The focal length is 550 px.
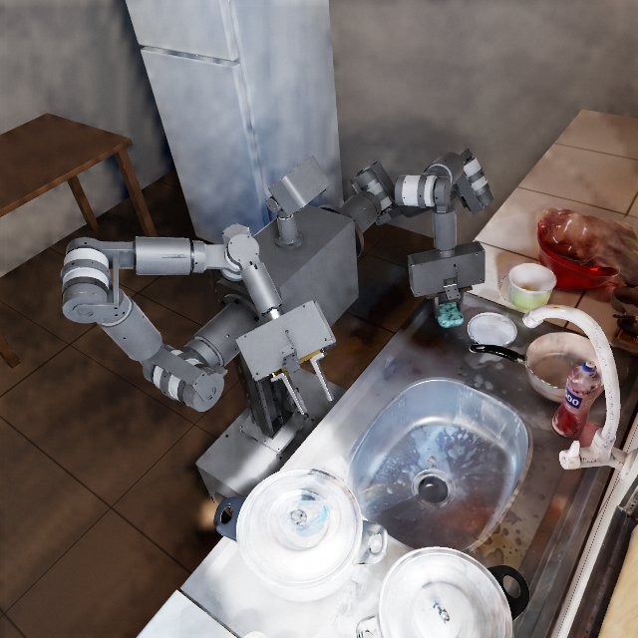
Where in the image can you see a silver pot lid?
(283,541)

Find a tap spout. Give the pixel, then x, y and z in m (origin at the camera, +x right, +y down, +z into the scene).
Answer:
[592,329], at (0.373, 0.014, 0.754)

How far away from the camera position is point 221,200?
117.42 inches

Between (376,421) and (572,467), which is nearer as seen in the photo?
(572,467)

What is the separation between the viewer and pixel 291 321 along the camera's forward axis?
3.174ft

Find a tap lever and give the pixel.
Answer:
(570, 461)

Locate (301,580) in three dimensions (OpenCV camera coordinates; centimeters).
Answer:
(-3.0, 44.8, 94.8)

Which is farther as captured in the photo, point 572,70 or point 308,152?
point 308,152

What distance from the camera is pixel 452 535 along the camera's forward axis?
1227 millimetres

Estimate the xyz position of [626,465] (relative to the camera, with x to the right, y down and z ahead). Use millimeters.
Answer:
(475, 225, 855)

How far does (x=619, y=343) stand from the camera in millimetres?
1381

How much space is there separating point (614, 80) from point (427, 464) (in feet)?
5.835

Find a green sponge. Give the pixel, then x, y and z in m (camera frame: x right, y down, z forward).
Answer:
(453, 315), at (0.303, -0.008, 1.252)

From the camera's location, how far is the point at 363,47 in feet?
9.019

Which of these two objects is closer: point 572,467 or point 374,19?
point 572,467

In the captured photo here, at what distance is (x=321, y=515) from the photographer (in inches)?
39.66

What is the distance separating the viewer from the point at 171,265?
0.975m

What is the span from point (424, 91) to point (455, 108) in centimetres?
17.6

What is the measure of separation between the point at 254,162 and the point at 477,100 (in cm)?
107.8

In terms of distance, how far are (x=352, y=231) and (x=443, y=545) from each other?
74.0cm

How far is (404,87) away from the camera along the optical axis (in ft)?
9.019
